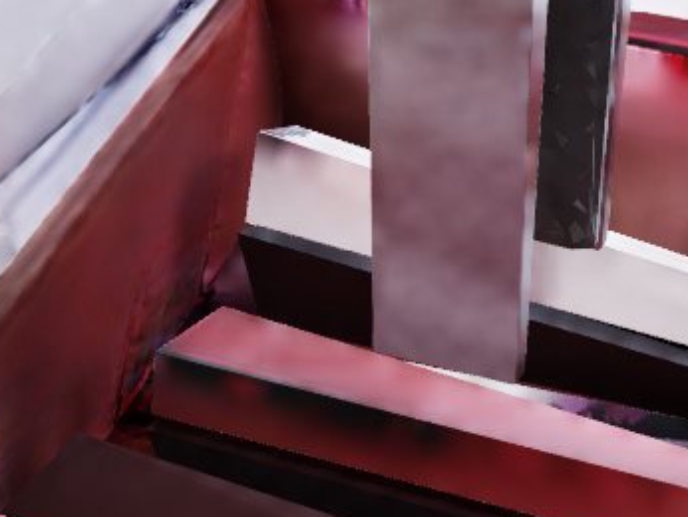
depth check: pixel (637, 337) vs pixel (418, 209), which is farther
A: pixel (418, 209) B: pixel (637, 337)
Answer: B
How much farther into the scene does pixel (205, 207) lie than pixel (521, 191)?
A: 28.0cm B: 10.9cm C: 6.8cm D: 17.5cm
Answer: B
Tell me the distance from the viewpoint to pixel (52, 251).
A: 13.5cm B: 28.5cm
Answer: B
From where this photo was taken, how far away is pixel (679, 283)?
A: 29.1cm B: 9.0cm C: 16.2cm D: 52.2cm
Answer: A
How much is the distance from pixel (555, 514) to pixel (52, 251)?
A: 16.7cm B: 9.8cm
Answer: B
How far from the camera would you say pixel (555, 514) is?
A: 17.8cm B: 8.2cm C: 12.1cm D: 26.3cm
Answer: D
Distance of pixel (205, 207) relative to pixel (521, 191)?
A: 12.2cm B: 25.7cm
Answer: A
Roughly how far is pixel (679, 283) from pixel (418, 209) in the actual scene?
A: 11.0cm B: 15.9cm C: 5.3cm D: 7.7cm
Answer: D
